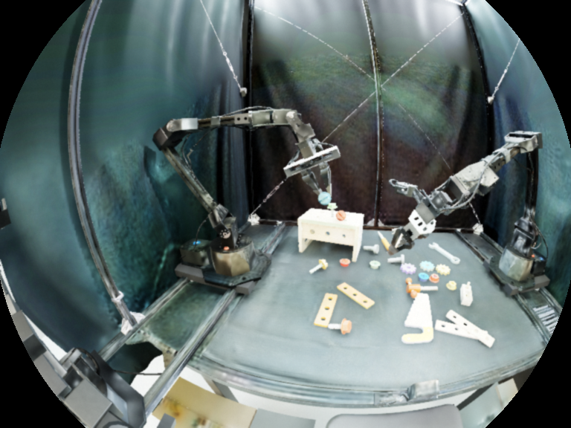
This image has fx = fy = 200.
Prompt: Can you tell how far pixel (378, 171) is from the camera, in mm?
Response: 771 mm

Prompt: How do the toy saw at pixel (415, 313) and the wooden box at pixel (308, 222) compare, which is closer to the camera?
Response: the toy saw

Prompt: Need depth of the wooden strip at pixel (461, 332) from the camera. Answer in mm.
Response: 268 mm

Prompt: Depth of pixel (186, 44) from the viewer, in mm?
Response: 432 mm

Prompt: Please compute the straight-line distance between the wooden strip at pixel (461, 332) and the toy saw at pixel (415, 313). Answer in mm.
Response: 129 mm

